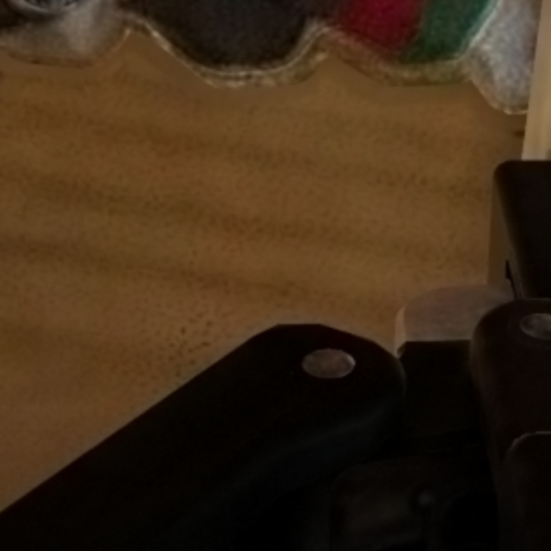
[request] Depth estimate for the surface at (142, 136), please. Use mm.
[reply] 205 mm
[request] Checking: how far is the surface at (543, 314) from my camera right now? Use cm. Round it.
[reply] 12 cm
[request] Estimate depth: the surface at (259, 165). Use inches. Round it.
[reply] 8 in
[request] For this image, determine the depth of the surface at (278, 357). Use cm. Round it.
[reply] 12 cm
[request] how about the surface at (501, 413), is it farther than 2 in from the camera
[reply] yes
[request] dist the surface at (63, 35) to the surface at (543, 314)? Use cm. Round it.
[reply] 10 cm
